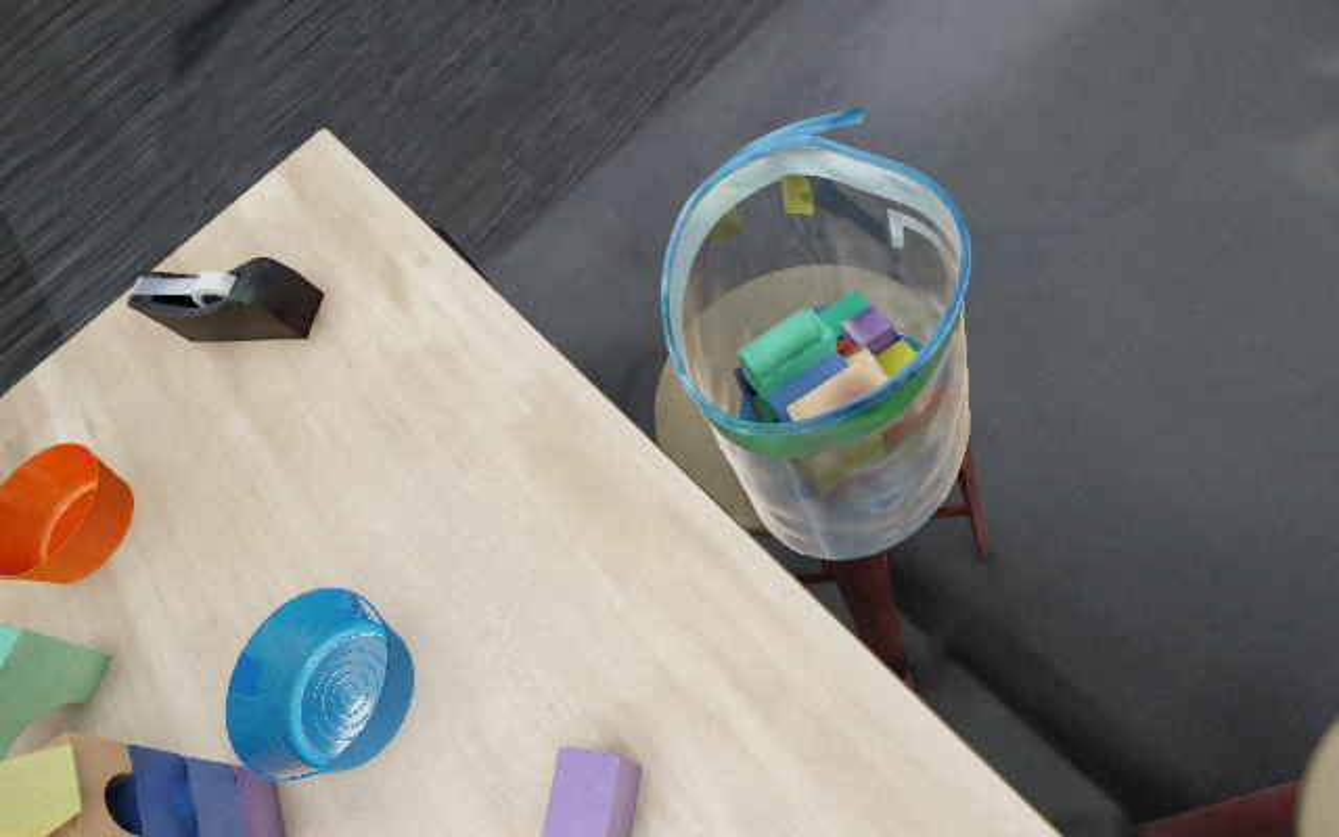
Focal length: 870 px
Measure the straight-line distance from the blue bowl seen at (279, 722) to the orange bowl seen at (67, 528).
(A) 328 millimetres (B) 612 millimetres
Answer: (A)
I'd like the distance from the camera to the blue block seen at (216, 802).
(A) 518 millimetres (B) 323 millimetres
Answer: (A)
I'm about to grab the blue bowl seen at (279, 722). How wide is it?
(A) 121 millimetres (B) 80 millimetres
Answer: (A)
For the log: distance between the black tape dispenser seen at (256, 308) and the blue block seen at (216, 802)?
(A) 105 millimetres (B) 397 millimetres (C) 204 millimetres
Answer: (B)
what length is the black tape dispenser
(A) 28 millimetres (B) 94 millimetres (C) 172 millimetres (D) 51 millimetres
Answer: (C)
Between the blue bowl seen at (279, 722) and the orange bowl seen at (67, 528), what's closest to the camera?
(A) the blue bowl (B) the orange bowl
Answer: (A)
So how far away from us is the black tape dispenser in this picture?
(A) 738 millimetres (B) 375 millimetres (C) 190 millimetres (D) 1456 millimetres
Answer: (A)
